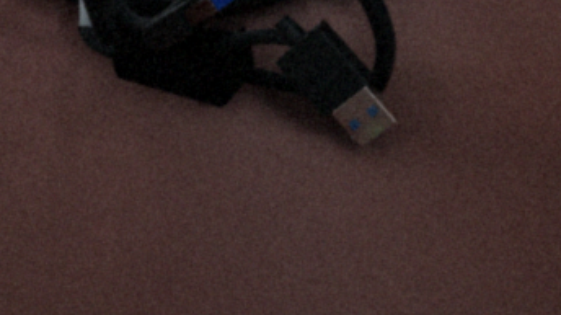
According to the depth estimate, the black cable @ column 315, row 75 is 17.0 cm from the camera.
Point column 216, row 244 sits 16.2 cm from the camera.
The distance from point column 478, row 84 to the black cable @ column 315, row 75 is 5.6 cm.
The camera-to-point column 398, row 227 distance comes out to 16.4 cm.
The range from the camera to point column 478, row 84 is 19.9 cm.
